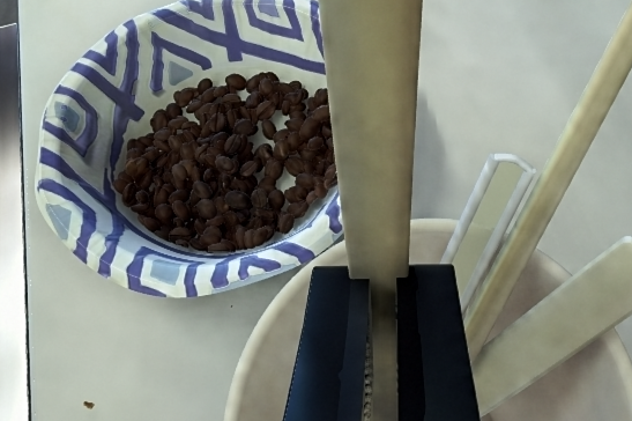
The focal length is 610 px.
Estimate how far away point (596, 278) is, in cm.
13.1
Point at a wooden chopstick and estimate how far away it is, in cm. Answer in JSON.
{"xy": [610, 82], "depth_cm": 11.7}
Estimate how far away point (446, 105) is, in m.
0.306
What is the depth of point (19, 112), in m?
0.366
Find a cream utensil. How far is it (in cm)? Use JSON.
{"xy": [490, 204], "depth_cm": 13.9}
